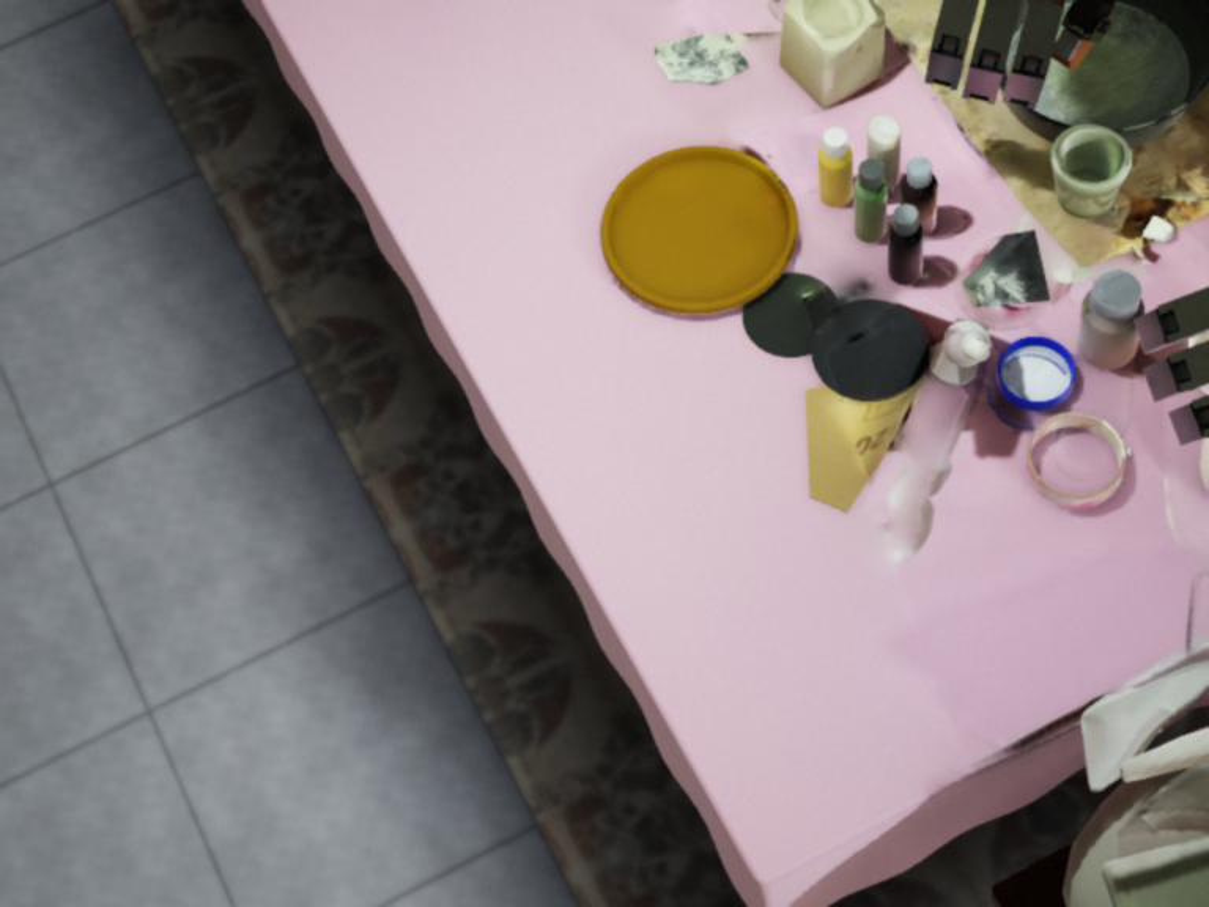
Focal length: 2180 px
The small pale green cup near <1077, 150> has a width of 0.07 metres.
From the image, the width of the round brown tray near <674, 244> is estimated at 0.20 metres.
The real width of the black round lid near <863, 366> is roughly 0.11 metres.
